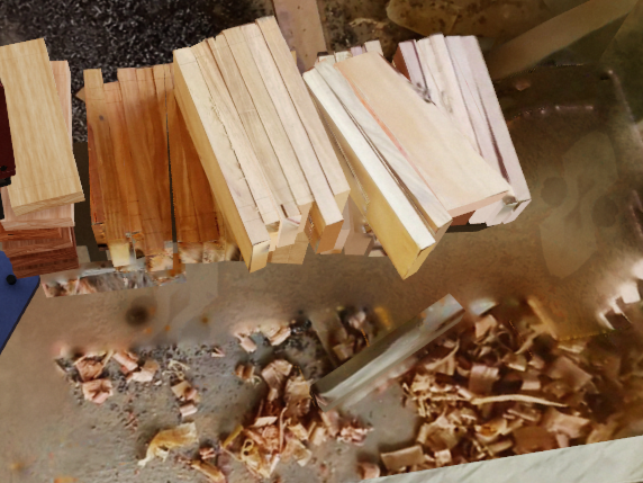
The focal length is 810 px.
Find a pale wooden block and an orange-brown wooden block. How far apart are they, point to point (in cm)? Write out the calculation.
Pale wooden block: at (261, 205), depth ≈ 84.5 cm
Orange-brown wooden block: at (157, 176), depth ≈ 93.1 cm
Offset in the image plane ≈ 12.6 cm
Depth offset = 93.1 − 84.5 = 8.6 cm
Total distance = √(offset in the image plane² + depth offset²) = √(12.6² + 8.6²) = 15.3 cm
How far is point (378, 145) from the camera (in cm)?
87.5
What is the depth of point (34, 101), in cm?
87.8
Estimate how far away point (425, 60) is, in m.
1.021
